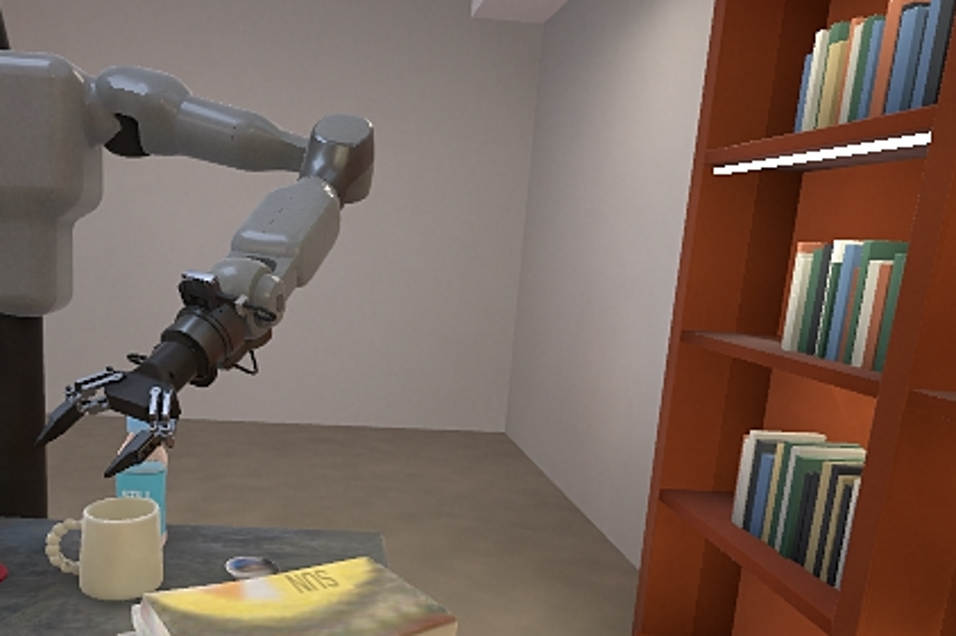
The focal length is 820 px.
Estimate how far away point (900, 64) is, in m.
1.460
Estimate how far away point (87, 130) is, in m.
1.233
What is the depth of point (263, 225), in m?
1.016
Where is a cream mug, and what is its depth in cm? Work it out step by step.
Position in the image: (121, 546)
Opposite edges: (45, 548), (163, 548)
Size in pixels = 163 − 45 = 118 px
Actual size ≈ 12.6 cm
Distance = focal length × actual size / size in pixels = 820 × 12.6 / 118 = 87.6 cm
